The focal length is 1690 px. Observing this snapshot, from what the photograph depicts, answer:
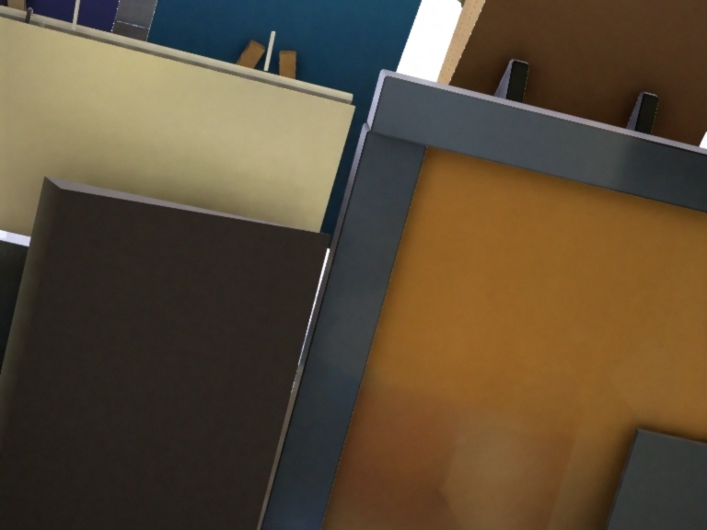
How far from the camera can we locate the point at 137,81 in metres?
0.798

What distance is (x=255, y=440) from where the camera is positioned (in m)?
0.787

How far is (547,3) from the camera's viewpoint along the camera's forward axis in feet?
3.136

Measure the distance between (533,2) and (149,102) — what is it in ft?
0.856

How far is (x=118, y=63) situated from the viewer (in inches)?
31.25

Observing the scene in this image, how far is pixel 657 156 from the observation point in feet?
2.718

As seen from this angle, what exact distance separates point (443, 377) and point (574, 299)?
78 mm

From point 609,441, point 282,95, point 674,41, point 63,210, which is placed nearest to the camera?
point 63,210

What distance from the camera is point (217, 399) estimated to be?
77.6 cm

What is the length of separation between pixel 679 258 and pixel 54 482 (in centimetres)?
33.0

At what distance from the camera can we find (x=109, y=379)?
2.483 ft

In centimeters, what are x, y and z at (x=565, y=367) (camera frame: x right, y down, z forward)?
(10.9, 5.3, 86.7)

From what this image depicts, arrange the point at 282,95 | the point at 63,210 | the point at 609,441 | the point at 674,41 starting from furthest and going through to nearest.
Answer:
1. the point at 674,41
2. the point at 609,441
3. the point at 282,95
4. the point at 63,210

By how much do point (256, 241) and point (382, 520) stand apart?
19.6 centimetres

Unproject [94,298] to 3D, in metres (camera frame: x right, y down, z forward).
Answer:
(-0.114, 0.015, 0.745)

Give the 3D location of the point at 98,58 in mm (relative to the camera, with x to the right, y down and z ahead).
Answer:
(-119, -97, 792)

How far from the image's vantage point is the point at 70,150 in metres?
0.803

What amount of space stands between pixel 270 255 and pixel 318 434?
13.0 centimetres

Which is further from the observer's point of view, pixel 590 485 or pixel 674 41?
pixel 674 41

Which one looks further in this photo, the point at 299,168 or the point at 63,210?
the point at 299,168

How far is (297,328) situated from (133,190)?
108 mm

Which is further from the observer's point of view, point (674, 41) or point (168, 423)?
point (674, 41)

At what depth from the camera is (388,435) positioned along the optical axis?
0.869m
